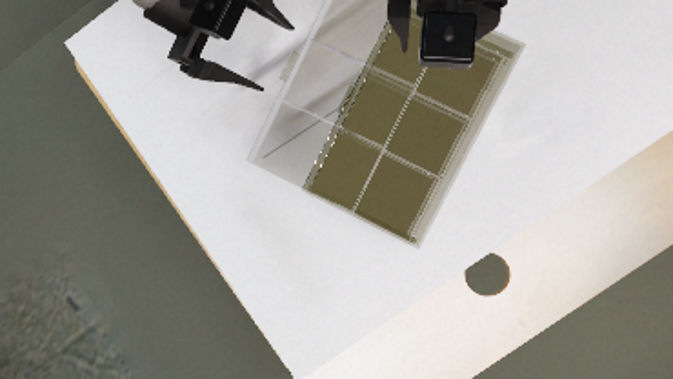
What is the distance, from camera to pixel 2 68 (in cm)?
150.3

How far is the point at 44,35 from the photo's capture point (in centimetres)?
150.4

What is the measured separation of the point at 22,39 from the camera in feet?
4.935

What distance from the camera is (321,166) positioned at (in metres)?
0.804
